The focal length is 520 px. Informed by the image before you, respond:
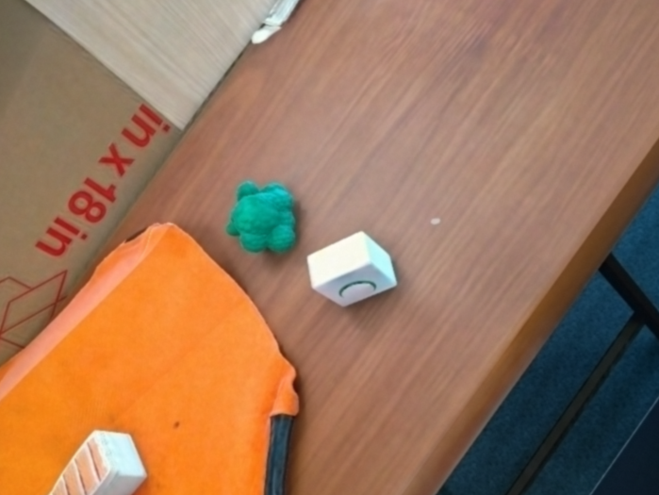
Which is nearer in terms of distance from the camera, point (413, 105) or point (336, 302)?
point (336, 302)

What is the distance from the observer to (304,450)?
0.282 m

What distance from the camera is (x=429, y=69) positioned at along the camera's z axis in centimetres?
34.0

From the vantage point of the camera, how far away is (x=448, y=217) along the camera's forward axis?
29.2cm

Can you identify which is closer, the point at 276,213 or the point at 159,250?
the point at 276,213

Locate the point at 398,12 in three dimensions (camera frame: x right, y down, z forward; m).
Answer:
(0.050, -0.171, 0.376)

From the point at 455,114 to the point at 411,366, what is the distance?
15.3 cm

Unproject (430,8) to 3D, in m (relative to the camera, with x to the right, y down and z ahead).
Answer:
(0.070, -0.167, 0.362)

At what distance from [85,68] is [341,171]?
22.2 centimetres

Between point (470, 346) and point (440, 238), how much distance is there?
63mm

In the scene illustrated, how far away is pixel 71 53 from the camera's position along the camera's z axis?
387mm

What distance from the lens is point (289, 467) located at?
28.2 centimetres

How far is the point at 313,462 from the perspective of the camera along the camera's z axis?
0.907 feet

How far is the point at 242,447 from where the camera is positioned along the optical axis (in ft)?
0.980

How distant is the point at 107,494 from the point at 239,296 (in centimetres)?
14.1

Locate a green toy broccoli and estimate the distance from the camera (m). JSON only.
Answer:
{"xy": [265, 208], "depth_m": 0.326}

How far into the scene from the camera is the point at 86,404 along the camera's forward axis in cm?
36.8

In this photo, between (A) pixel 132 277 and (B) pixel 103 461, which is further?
(A) pixel 132 277
